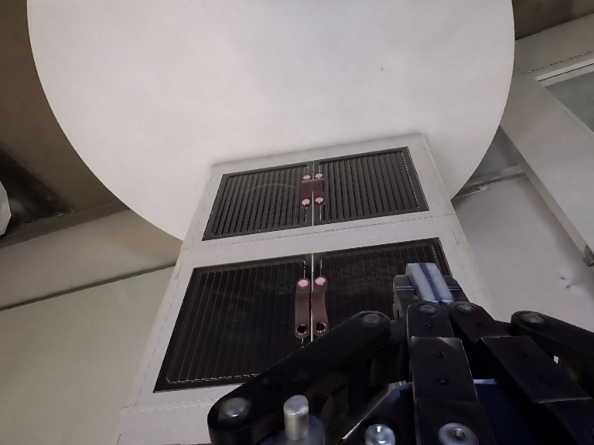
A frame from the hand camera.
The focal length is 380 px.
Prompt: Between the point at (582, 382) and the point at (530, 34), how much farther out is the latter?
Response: 1213 millimeters.

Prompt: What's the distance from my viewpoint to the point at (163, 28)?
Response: 695 millimeters.

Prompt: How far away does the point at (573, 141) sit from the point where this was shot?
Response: 858 millimeters.

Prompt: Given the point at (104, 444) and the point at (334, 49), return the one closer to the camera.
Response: The point at (334, 49).

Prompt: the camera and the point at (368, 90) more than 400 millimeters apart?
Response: Yes.

